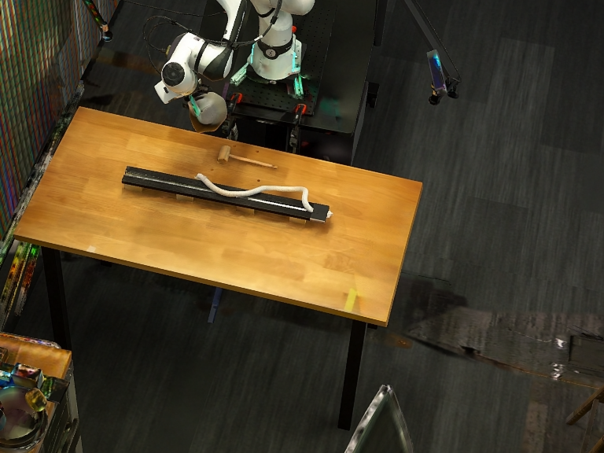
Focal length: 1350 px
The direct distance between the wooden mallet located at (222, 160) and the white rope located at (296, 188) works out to 28 centimeters.
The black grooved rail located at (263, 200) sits 433 centimeters from the camera.
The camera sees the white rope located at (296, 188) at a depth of 438 centimeters.
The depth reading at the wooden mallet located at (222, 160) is 447 centimeters.
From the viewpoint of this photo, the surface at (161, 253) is 423 centimeters away.
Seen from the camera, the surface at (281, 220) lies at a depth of 435 centimeters.
